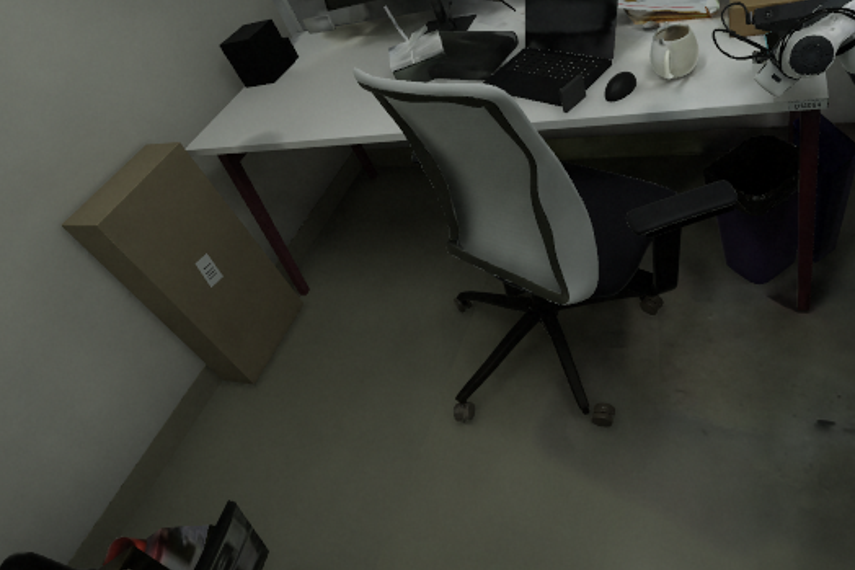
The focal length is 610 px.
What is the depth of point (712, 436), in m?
1.575
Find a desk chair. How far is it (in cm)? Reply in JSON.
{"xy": [491, 200], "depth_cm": 139.8}
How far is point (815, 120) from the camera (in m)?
1.414
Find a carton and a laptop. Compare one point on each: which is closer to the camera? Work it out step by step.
Carton: pixel (165, 226), depth ≈ 182.3 cm
Laptop: pixel (565, 25), depth ≈ 165.0 cm
Comparison: 165.0 < 182.3
Closer to the camera: laptop
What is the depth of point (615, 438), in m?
1.644
